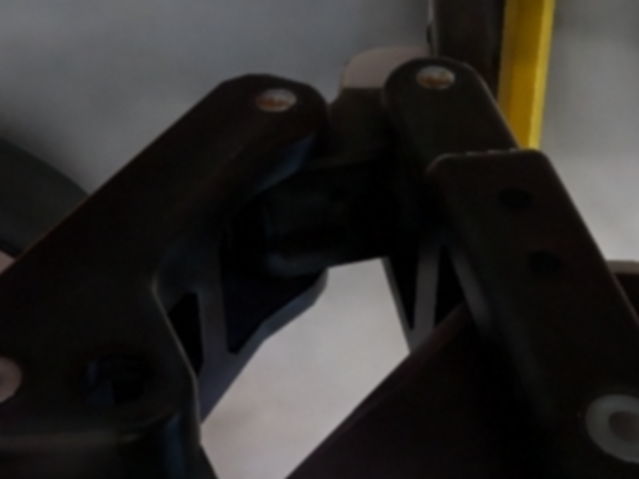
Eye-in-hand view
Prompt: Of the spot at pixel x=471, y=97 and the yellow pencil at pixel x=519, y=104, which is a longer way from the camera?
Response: yellow pencil at pixel x=519, y=104

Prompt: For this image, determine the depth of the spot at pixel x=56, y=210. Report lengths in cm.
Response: 18.1

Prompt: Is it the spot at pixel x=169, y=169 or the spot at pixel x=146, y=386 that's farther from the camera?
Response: spot at pixel x=169, y=169

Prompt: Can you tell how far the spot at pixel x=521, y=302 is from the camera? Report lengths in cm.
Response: 8.3

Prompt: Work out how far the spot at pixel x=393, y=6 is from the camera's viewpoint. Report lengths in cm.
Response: 17.3

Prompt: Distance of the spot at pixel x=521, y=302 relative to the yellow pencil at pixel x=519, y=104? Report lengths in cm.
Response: 9.7

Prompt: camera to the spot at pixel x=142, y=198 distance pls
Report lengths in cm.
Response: 10.2

